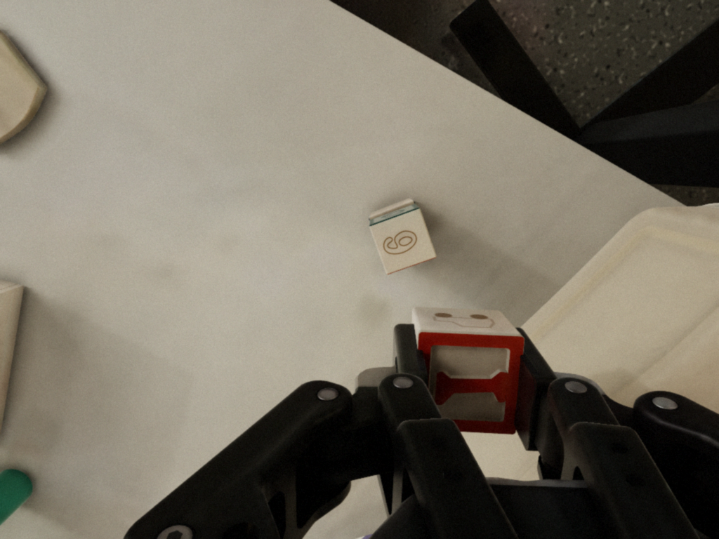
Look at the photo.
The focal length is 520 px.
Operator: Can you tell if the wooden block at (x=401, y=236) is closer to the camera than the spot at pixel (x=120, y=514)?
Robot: yep
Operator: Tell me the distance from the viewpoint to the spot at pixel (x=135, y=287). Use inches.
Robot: around 14.1 in
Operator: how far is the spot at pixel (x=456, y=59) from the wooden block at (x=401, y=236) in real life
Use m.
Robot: around 0.840 m
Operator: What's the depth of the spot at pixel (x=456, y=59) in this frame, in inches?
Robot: around 39.7 in
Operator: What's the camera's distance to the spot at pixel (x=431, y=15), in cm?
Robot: around 99.4 cm
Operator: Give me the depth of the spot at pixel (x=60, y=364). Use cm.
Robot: around 37.2 cm
